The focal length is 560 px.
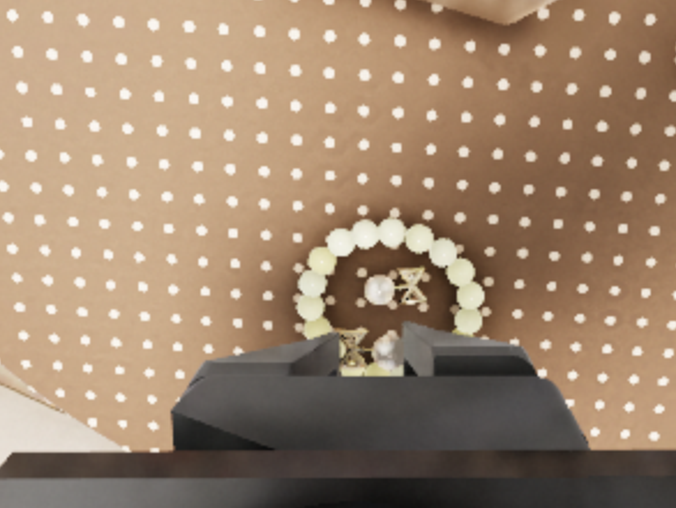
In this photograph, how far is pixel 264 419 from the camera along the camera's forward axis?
0.10 m

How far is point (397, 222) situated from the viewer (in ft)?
0.66

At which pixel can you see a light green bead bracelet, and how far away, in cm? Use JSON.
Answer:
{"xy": [416, 243], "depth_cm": 19.9}

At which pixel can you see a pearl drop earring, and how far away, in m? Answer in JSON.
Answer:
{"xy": [388, 359], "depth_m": 0.175}

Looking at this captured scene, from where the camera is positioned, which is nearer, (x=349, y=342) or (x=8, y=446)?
(x=349, y=342)

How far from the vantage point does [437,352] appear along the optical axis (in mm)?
107

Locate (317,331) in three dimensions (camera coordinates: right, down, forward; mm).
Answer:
(-7, 29, 213)

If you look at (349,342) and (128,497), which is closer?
(128,497)

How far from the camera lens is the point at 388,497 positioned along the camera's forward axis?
8.0 cm

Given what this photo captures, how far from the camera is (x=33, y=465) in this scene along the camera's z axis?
8.6 cm

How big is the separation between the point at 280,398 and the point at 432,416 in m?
0.03

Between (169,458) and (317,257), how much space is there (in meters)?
0.12

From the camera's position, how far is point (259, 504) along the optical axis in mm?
82

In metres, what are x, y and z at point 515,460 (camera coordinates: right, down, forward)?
(0.026, 0.030, 0.081)

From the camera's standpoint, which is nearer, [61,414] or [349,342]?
[349,342]

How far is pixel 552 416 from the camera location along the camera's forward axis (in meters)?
0.09

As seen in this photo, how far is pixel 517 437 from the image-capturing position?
0.09 meters
